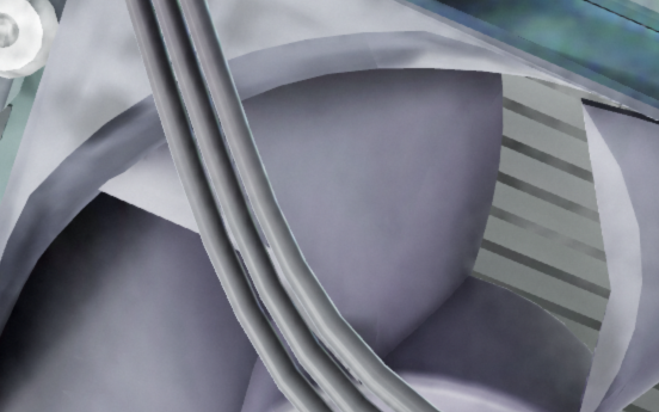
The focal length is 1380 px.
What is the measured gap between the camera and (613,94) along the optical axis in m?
0.085

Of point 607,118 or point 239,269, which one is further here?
point 607,118

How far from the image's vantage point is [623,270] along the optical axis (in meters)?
0.093

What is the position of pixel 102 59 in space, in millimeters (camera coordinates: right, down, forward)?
(-14, -9, 89)

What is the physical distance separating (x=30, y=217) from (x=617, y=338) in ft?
0.135

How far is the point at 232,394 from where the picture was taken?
0.357 ft

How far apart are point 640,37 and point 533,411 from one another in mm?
28

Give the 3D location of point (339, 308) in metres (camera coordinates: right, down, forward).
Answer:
(0.001, 0.007, 0.099)

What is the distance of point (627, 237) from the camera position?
9.1 cm

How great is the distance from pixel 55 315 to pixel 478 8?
0.041 meters

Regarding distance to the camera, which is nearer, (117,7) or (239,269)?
(239,269)

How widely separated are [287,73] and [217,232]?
1.31 inches

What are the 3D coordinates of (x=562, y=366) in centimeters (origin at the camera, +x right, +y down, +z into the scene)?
(1.8, 1.2, 10.5)

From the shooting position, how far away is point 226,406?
0.108 metres

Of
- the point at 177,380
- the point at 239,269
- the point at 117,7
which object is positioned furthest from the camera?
the point at 177,380

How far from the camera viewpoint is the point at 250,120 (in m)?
0.097

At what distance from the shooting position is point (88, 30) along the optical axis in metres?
0.088

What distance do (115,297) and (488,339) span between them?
0.030 meters

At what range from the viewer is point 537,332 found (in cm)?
10.8

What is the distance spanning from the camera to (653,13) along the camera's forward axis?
0.112 metres

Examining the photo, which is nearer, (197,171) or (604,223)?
(197,171)

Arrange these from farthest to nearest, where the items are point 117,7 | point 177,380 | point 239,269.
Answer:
point 177,380, point 117,7, point 239,269
